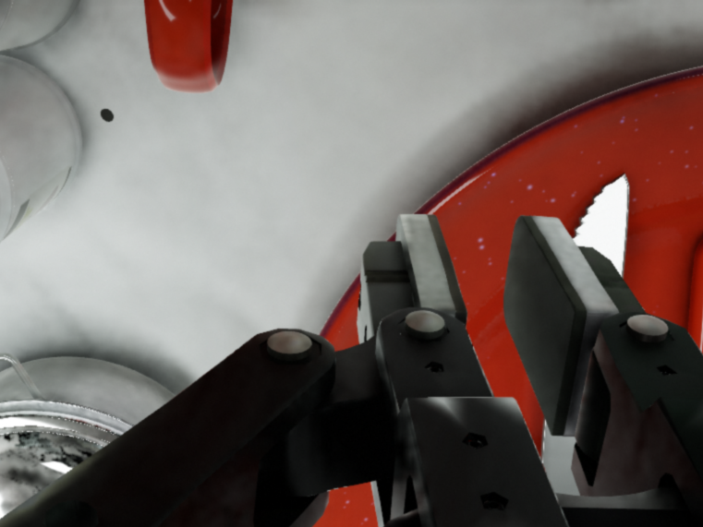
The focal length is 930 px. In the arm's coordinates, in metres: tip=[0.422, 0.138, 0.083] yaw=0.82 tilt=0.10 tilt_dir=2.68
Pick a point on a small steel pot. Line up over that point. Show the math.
Small steel pot: at (98, 379)
Where the gripper would land: (422, 149)
Gap right in the image ≈ -0.088 m
Gap up in the image ≈ -0.064 m
Image right, in the arm's axes = (cos(yaw), sin(yaw)) = (cos(0.82), sin(0.82)) = (0.682, 0.731)
Image up, in the arm's axes = (-sin(yaw), cos(yaw)) = (-0.731, 0.682)
Move = gap right * image right + gap up * image up = -0.088 * (0.682, 0.731) + (-0.064) * (-0.731, 0.682) = (-0.013, -0.108) m
Target = tip + move = (0.422, 0.138) + (-0.013, -0.108) = (0.409, 0.030) m
Length of the move = sqrt((-0.013)^2 + (-0.108)^2) = 0.109 m
Already lined up (within 0.02 m)? 0.109 >= 0.02, so no
